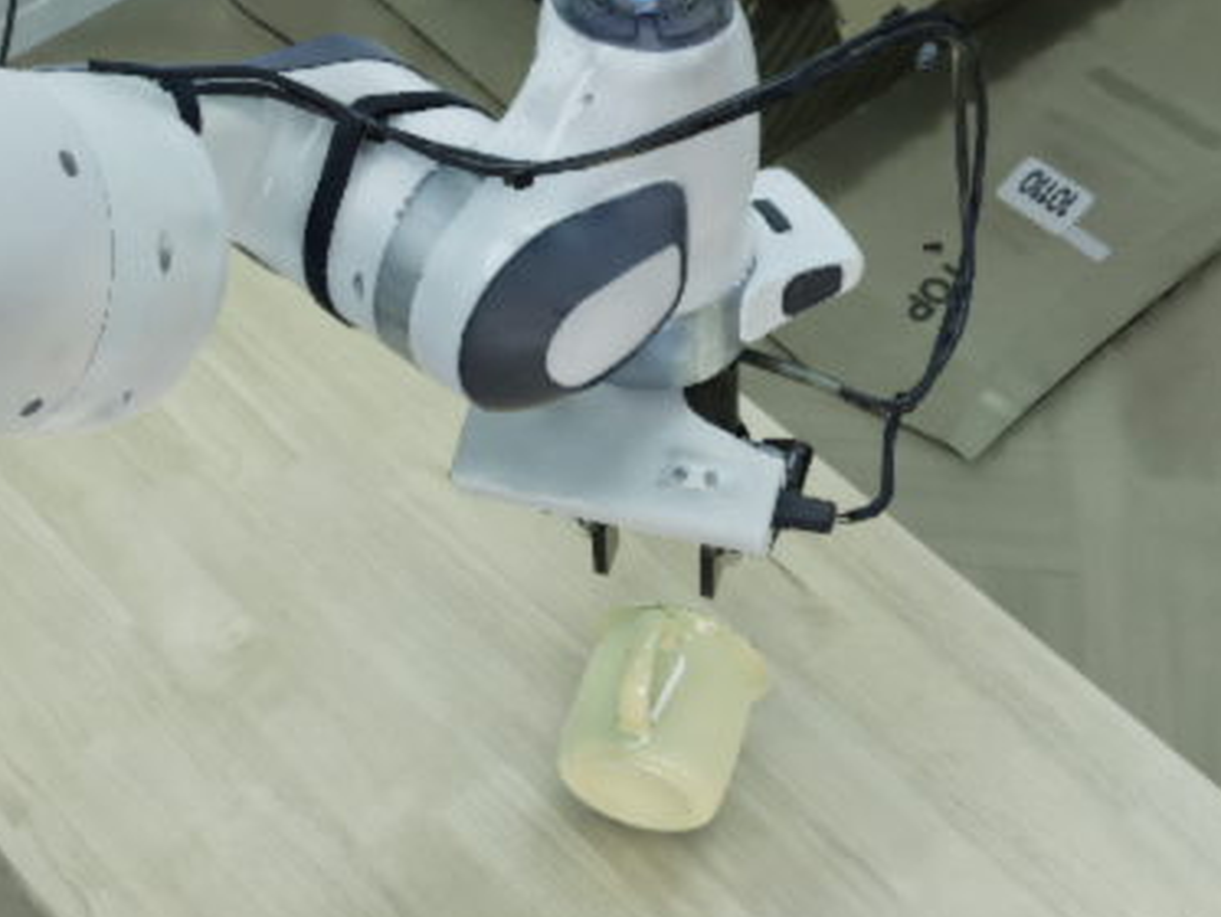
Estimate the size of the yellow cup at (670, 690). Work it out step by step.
True size ≈ 11.7 cm
Edges: (634, 824), (692, 612)
Size in pixels = √((692 - 634)² + (824 - 612)²) = 220 px
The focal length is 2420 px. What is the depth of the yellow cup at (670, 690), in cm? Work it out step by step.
Distance = focal length × true size / size in pixels = 2420 × 11.7 / 220 = 128.7 cm
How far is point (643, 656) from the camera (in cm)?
119.1
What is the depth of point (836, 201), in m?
2.486
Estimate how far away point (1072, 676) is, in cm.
130.9
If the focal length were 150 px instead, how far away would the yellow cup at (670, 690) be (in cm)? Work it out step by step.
Distance = focal length × true size / size in pixels = 150 × 11.7 / 220 = 8.0 cm
